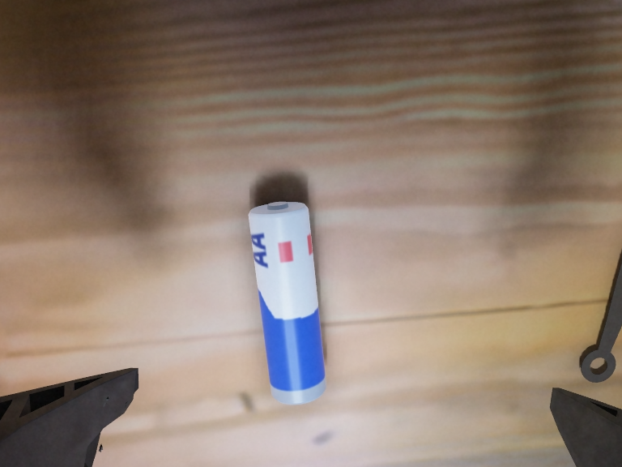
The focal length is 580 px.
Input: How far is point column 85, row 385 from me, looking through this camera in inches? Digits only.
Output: 4.0
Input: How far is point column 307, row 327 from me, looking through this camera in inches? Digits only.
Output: 5.5
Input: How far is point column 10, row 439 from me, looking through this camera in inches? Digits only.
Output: 3.0
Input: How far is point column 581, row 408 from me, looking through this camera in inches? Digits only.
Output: 4.0
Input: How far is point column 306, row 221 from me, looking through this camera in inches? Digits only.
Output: 5.4
